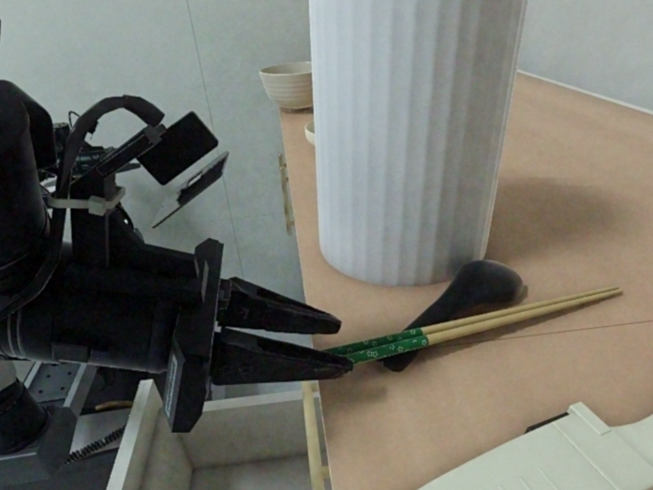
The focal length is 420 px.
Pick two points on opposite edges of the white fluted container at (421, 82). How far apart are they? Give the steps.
Physical size ≈ 13.6 cm
Edge pixels: (314, 137), (506, 128)
Size in the image = √((506 − 314)² + (137 − 128)²) = 192 px
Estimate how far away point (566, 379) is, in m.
0.25
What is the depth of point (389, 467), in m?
0.21
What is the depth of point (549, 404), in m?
0.24
